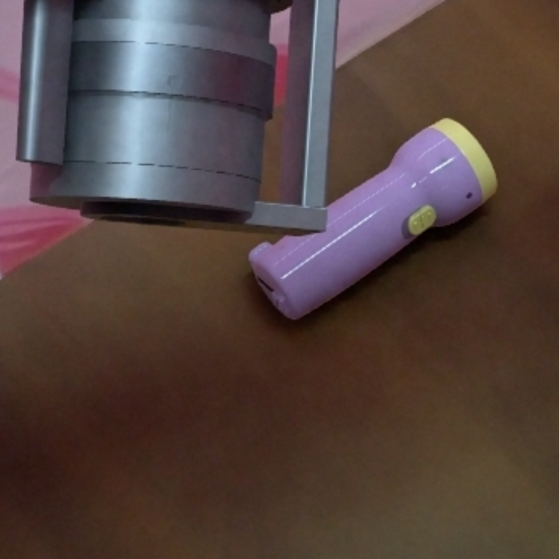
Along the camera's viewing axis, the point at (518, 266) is 917 mm out.
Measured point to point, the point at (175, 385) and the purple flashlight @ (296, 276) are 75 mm apart.
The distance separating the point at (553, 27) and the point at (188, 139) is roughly 512 mm.
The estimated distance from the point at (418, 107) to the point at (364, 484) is 213 mm.
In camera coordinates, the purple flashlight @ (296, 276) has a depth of 879 mm.
